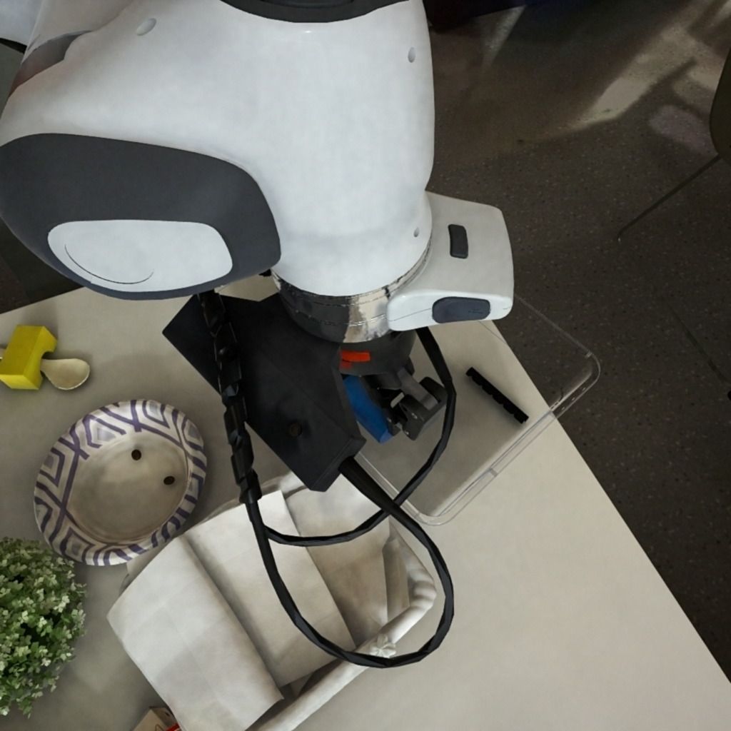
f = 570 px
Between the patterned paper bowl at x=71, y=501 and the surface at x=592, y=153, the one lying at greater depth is the surface at x=592, y=153.
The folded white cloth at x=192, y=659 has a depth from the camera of 37.0cm.
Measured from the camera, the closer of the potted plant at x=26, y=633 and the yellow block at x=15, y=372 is the potted plant.
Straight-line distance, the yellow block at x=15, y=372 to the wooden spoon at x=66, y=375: 4.6cm.
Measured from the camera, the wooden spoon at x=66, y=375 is 59.5cm away.
